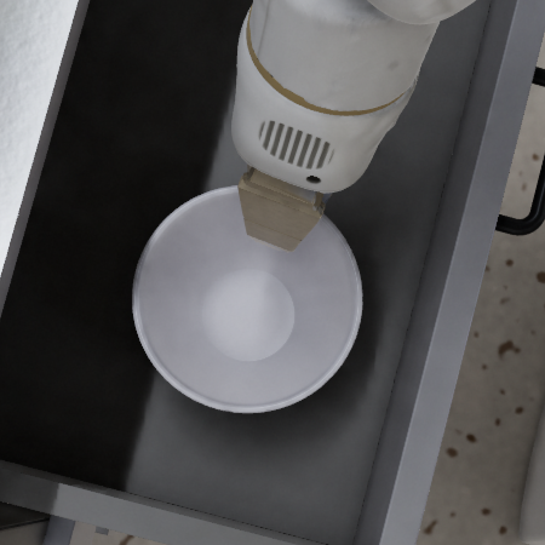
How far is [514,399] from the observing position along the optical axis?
1.284 metres

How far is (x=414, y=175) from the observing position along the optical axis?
73.4 centimetres

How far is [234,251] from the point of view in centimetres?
70.6

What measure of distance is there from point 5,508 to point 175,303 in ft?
0.764

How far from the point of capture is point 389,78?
0.502 metres

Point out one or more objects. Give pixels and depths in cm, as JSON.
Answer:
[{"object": "white bowl", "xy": [247, 332], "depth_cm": 70.7}]

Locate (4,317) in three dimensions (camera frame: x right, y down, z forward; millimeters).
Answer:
(-165, 28, 711)

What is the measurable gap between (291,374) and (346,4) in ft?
0.881

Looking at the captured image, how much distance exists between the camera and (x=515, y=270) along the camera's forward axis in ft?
4.300

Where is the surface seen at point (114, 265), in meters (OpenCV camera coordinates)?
(-0.098, -0.004, 0.719)

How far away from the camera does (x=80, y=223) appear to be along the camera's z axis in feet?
2.372

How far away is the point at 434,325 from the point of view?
597 mm

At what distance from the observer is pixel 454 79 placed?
746 millimetres
